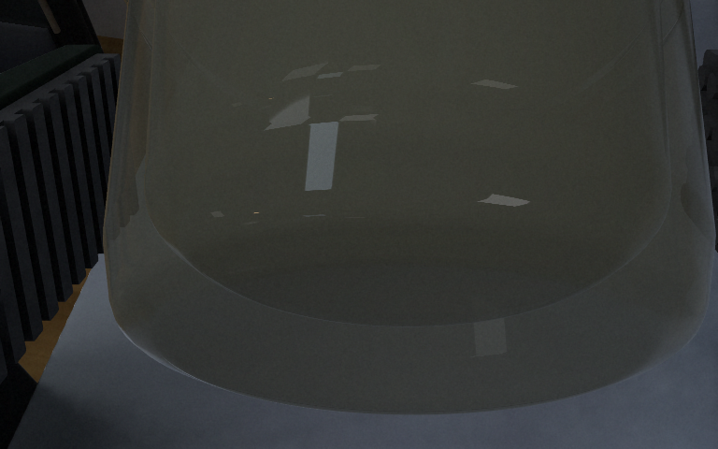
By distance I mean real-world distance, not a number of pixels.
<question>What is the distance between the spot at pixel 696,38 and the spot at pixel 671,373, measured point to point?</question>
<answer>138 millimetres.</answer>
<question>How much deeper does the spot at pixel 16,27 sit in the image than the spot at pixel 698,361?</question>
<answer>1178 millimetres.</answer>
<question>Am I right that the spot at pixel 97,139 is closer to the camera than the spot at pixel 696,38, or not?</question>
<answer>Yes.</answer>
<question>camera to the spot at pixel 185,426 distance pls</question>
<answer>243 millimetres.</answer>
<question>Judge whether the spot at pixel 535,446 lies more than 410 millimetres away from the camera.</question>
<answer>No.</answer>
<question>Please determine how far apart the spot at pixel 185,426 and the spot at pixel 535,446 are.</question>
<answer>99 millimetres.</answer>
